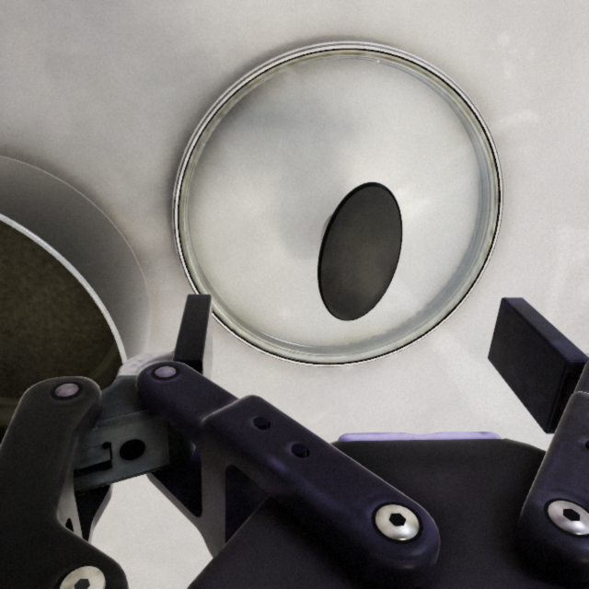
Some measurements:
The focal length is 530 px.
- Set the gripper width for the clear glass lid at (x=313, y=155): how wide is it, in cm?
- 17 centimetres
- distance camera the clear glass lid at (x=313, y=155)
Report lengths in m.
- 0.24 metres
